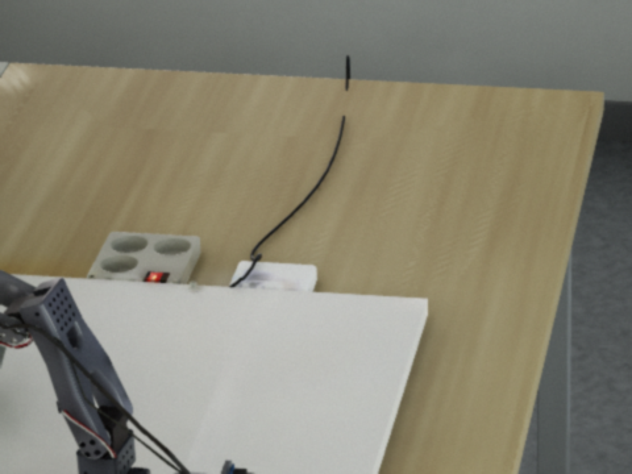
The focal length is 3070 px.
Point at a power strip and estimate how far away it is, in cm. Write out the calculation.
Position in the image: (121, 257)
Edges: (98, 255), (197, 260)
Apparent size = sqrt((197 - 98)^2 + (260 - 255)^2) = 99 px
True size: about 10.0 cm
Distance from the camera = focal length * true size / apparent size = 3070 * 10.0 / 99 = 310.1 cm
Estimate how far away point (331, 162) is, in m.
3.335
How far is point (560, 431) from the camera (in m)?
3.635
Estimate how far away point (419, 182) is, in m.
3.297
